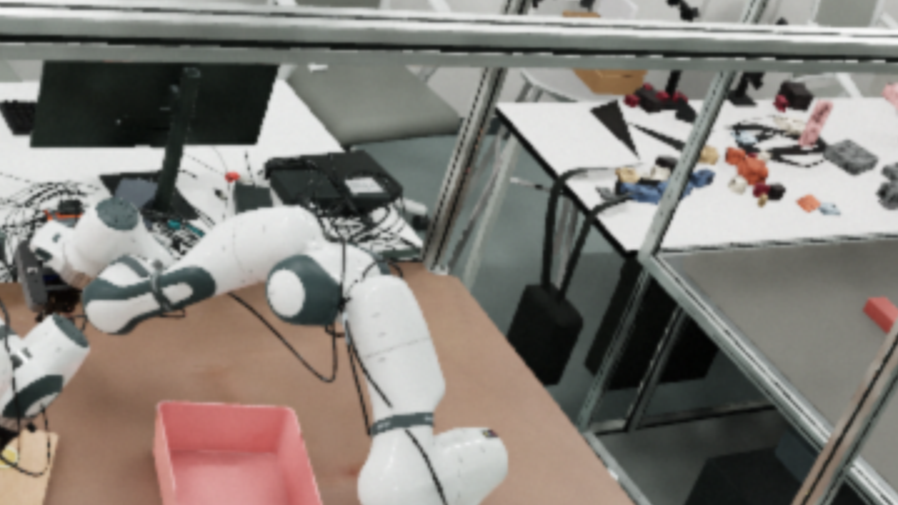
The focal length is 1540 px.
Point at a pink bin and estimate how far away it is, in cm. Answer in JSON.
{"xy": [226, 453], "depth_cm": 271.7}
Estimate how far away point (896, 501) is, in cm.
324.6
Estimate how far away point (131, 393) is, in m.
2.77
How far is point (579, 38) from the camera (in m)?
1.57
